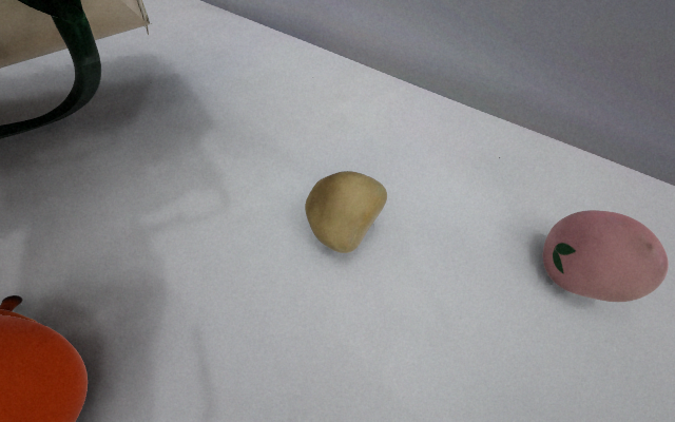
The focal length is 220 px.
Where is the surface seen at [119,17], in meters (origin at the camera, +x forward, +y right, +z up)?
(0.203, -0.203, 0.180)

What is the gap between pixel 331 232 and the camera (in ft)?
0.469

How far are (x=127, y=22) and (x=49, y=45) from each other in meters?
0.072

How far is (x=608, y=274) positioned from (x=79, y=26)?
362 mm

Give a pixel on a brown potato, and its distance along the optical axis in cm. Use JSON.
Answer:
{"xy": [327, 208], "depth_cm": 14.2}

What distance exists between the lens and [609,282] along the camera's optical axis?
0.146m

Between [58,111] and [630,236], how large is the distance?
0.478 m

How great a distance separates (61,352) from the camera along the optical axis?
0.300 feet

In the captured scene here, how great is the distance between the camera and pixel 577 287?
16.1 cm

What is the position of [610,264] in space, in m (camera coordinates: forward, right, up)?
(0.143, 0.180, -0.035)

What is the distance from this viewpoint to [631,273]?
13.9 centimetres

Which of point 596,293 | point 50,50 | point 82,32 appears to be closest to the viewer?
point 82,32

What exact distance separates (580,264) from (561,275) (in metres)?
0.020

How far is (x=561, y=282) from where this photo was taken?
0.172 metres

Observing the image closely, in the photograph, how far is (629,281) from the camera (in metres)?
0.140

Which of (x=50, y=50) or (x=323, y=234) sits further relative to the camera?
(x=50, y=50)

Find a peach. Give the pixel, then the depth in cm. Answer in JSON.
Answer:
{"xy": [599, 237], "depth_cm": 14.9}

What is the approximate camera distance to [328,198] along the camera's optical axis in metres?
0.143

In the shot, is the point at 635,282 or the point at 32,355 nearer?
the point at 32,355
